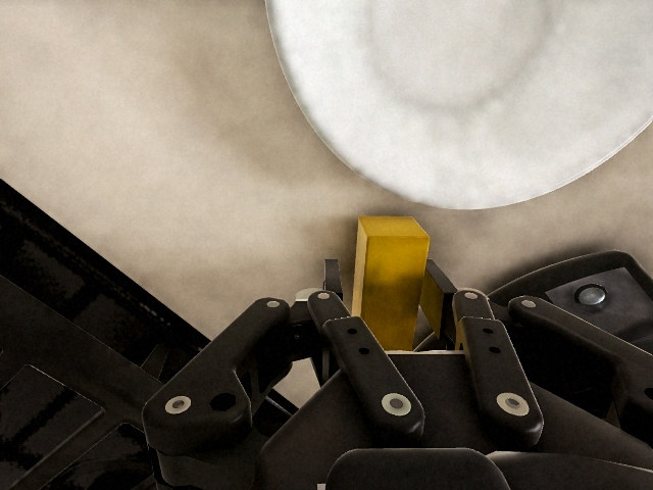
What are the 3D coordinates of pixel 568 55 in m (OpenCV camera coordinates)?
(0.093, -0.073, 0.131)

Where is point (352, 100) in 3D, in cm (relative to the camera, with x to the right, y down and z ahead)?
(0.9, -5.2, 12.2)

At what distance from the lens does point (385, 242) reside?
5.66 inches

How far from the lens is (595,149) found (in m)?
0.12

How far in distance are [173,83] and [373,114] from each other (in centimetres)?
8.4

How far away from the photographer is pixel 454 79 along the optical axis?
0.461 feet

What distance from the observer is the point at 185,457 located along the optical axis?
0.244 ft

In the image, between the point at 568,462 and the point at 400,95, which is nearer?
the point at 568,462

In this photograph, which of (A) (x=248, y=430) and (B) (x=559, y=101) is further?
(B) (x=559, y=101)

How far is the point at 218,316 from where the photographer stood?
188mm

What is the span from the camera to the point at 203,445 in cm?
7.4

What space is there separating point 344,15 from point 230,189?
0.09 metres

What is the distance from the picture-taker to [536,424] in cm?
6.8

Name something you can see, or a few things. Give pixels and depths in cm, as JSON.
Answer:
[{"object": "grate", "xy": [123, 382], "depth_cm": 16.0}]

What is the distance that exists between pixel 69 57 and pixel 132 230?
74 mm

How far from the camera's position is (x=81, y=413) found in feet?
0.82

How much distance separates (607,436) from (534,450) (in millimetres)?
18

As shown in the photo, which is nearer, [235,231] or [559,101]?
[559,101]
